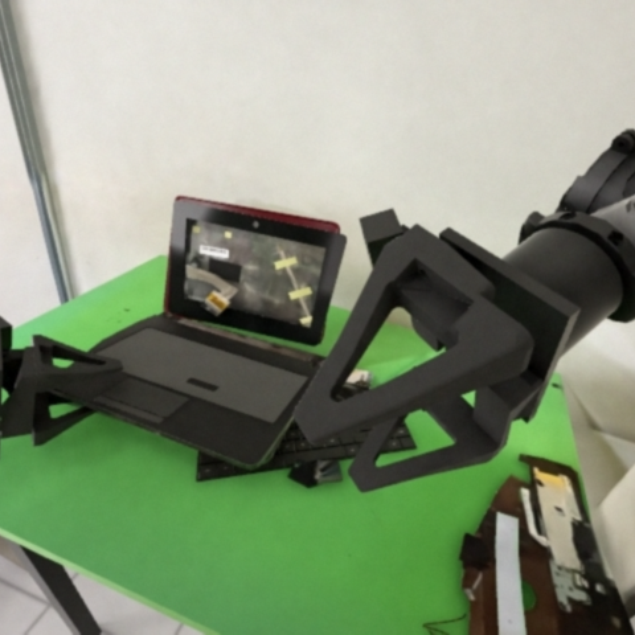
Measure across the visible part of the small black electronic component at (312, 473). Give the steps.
Actual span ≈ 5.8 cm
Endpoints: (288, 473), (342, 473)
Apparent span = 342 - 288 = 54 px
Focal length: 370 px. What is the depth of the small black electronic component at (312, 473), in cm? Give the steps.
Distance from the camera = focal length * actual span / apparent span = 370 * 5.8 / 54 = 39.7 cm
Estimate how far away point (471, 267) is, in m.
0.13
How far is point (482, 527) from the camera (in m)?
0.38
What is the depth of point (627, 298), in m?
0.18
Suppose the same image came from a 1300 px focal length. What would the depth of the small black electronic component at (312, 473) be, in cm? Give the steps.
Distance from the camera = focal length * actual span / apparent span = 1300 * 5.8 / 54 = 139.6 cm
